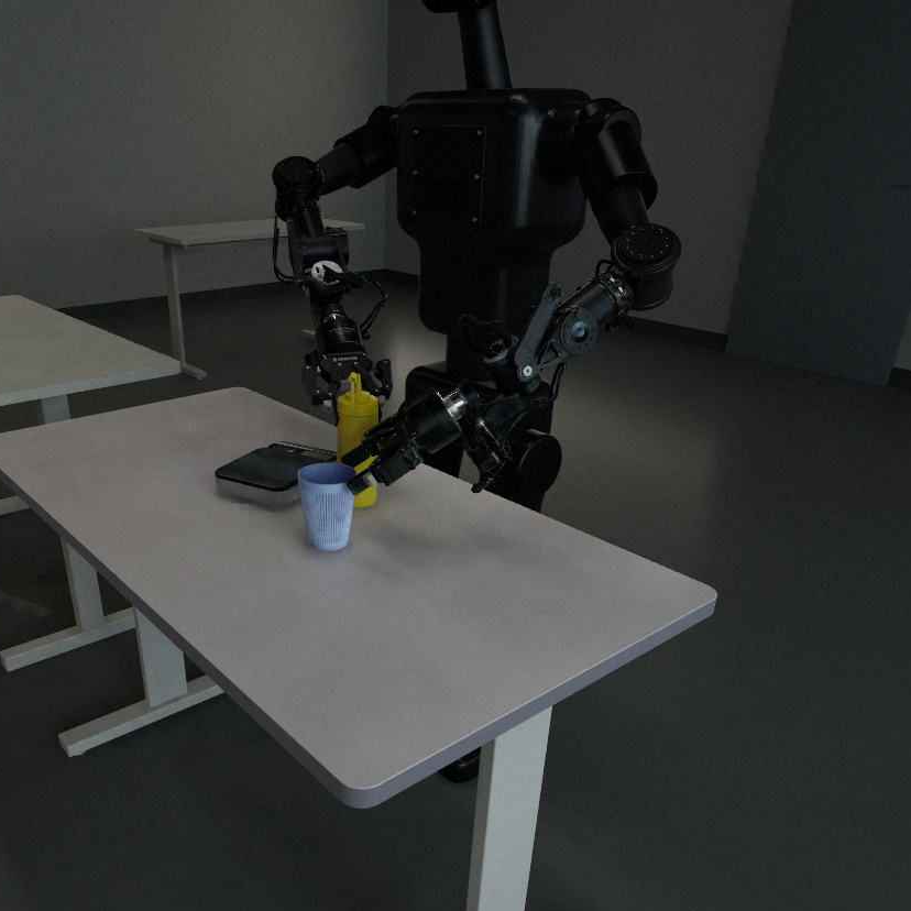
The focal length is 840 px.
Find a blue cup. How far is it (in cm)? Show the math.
Position in the image: (326, 513)
Edge pixels: (317, 549), (328, 462)
Apparent size = sqrt((328 - 317)**2 + (549 - 462)**2) = 88 px
Actual size ~ 12.6 cm
Depth = focal length * actual size / apparent size = 840 * 12.6 / 88 = 120.3 cm
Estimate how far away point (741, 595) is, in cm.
255.5
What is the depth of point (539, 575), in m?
1.114
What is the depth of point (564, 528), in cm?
124.3
